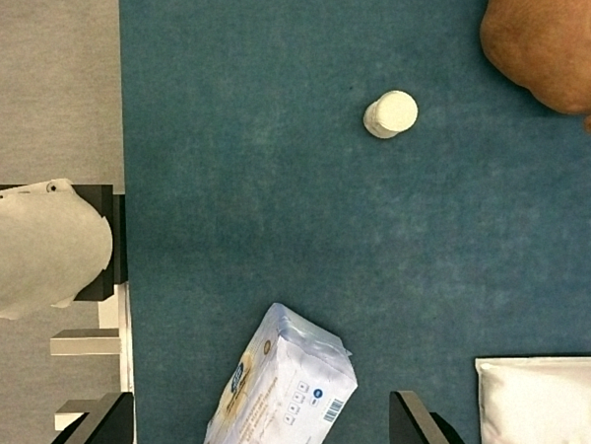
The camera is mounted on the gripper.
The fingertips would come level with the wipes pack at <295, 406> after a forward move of 0.196 m.
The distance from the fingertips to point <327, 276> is 0.309 m.
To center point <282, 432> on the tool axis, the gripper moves 0.010 m to the right and 0.202 m down.
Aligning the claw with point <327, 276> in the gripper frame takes 0.080 m to the right and 0.058 m down.
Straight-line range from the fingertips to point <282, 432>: 0.282 m.
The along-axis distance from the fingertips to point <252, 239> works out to 0.297 m.
